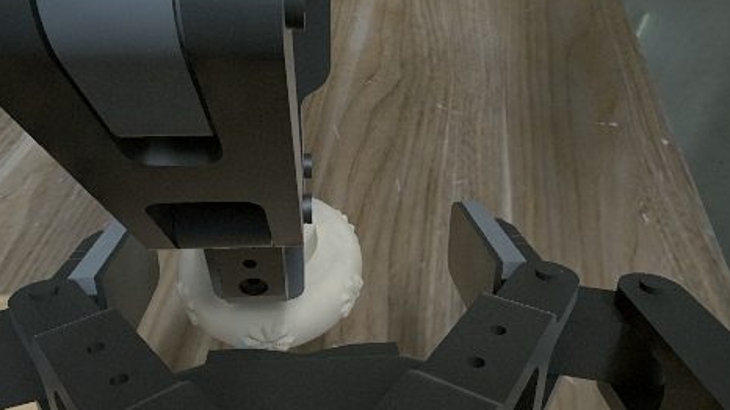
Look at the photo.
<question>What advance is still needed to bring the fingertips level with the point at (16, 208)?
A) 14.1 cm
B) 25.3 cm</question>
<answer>A</answer>
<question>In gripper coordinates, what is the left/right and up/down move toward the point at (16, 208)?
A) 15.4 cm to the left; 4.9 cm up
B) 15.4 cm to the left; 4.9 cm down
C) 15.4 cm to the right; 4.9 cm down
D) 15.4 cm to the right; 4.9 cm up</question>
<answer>B</answer>
